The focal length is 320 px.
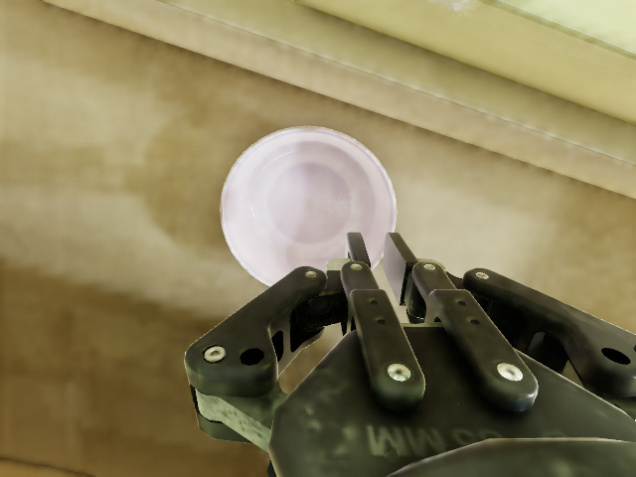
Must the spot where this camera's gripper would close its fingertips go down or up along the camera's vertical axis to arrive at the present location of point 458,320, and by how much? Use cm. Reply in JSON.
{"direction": "down", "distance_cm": 1.7}

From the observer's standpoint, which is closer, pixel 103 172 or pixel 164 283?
pixel 103 172

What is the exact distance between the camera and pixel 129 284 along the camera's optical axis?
276 mm

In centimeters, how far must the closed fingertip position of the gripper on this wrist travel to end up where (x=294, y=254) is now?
9.6

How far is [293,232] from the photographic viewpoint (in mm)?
252

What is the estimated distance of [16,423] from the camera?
33.7 centimetres

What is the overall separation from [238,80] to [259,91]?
16 millimetres

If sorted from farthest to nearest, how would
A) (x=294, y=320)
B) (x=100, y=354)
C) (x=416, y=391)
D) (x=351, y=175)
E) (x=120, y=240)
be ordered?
(x=100, y=354)
(x=120, y=240)
(x=351, y=175)
(x=294, y=320)
(x=416, y=391)

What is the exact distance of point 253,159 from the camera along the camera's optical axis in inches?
8.26

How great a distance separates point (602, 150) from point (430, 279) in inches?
2.48

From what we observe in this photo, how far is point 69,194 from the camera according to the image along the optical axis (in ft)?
0.811

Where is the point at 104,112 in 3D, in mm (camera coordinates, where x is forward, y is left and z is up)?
(226, 151, 89)

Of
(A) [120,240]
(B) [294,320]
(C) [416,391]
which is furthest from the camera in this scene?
(A) [120,240]

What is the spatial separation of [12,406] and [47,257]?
191 mm

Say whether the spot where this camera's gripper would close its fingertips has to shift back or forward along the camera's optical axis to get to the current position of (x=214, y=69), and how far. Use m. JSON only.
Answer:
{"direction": "forward", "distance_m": 0.043}

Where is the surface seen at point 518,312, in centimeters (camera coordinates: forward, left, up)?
(11.7, -7.4, -2.7)

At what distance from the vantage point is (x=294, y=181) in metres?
0.238

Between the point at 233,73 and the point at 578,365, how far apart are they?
0.771 ft

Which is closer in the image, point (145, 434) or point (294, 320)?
point (294, 320)

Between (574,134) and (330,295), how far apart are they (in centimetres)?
9.0

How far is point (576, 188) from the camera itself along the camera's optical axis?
0.243 metres

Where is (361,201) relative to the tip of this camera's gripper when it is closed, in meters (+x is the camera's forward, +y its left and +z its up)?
(0.069, -0.004, 0.034)

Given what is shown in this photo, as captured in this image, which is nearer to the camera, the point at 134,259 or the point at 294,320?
the point at 294,320

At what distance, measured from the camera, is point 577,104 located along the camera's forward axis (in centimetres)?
8.7

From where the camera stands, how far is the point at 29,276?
0.897ft

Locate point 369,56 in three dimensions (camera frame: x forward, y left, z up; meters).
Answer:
(0.083, -0.013, 0.048)

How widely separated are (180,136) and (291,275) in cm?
16.9
